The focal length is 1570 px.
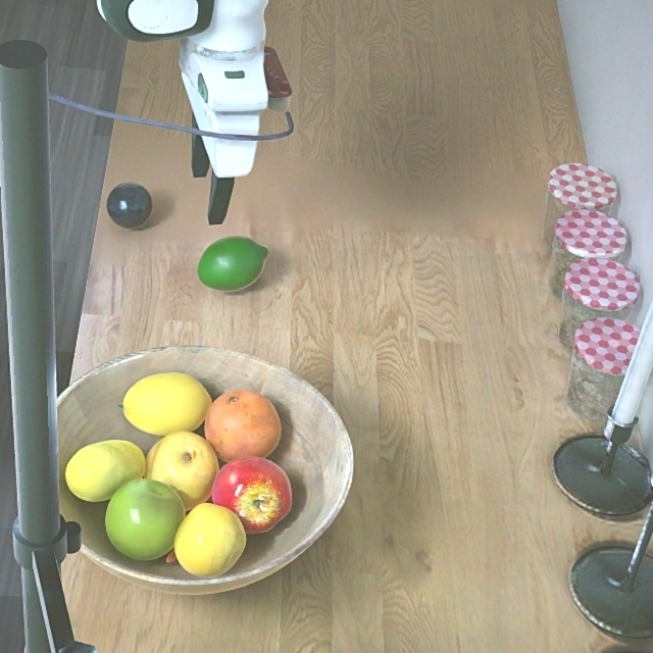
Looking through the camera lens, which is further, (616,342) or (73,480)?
(616,342)

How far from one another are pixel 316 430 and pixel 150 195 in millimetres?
482

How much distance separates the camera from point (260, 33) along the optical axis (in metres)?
1.616

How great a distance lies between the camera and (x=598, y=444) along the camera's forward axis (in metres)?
1.771

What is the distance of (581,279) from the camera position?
1846mm

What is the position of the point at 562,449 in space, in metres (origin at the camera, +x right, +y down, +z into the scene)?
(0.265, 0.138, 1.760)

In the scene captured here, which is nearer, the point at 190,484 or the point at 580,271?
the point at 190,484

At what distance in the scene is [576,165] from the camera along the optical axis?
201.4cm

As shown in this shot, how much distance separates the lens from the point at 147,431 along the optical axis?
63.58 inches

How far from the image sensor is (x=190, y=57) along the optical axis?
5.304ft

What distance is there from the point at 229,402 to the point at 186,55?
0.362 m

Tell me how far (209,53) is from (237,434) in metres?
0.389

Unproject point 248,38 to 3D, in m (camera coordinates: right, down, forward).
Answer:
(-0.080, -0.294, 1.602)

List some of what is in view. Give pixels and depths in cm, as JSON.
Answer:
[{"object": "yellow fruit", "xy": [207, 525], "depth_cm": 149.9}, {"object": "orange fruit", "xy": [250, 414], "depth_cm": 158.7}, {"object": "yellow lemon", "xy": [168, 414], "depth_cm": 159.9}, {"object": "green lemon", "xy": [231, 273], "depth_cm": 186.0}, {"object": "black candle holder", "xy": [590, 480], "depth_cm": 172.8}]

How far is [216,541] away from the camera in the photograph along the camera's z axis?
1496 millimetres

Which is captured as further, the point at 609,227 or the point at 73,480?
the point at 609,227

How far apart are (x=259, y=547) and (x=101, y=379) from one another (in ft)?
0.790

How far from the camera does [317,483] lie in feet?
5.220
